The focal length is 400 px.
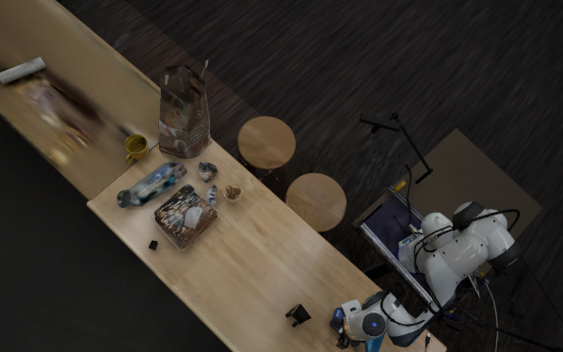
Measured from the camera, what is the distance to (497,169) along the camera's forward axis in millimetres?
2153

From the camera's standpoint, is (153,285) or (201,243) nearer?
(201,243)

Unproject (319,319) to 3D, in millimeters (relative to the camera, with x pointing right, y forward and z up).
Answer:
(154, 1623, -582)

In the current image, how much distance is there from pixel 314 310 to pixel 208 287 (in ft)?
1.453

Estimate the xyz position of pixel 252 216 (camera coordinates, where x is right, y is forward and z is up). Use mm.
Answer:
(-126, 1752, -175)

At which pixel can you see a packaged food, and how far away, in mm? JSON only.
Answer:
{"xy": [191, 208], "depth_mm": 1630}

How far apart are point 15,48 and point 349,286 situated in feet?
6.278

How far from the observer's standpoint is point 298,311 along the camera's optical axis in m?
1.465

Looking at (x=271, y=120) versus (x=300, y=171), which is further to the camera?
(x=300, y=171)

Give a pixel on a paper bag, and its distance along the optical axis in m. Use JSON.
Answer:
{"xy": [184, 132], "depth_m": 1.617}

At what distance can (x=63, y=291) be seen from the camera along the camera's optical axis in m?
2.424

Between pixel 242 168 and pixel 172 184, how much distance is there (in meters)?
0.320

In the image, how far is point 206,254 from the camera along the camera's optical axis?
1660mm

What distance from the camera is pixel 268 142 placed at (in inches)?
89.38

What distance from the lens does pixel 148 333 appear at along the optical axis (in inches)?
94.35

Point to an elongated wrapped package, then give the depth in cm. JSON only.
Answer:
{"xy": [172, 169], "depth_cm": 169.5}

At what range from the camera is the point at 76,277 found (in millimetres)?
2464

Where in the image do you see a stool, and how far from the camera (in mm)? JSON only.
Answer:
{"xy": [265, 146], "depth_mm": 2259}

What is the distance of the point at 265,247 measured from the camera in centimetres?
170.6

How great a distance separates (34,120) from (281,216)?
118.6cm

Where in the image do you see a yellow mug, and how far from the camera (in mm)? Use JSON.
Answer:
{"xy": [141, 151], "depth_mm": 1785}

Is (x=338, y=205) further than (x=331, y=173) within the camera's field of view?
No
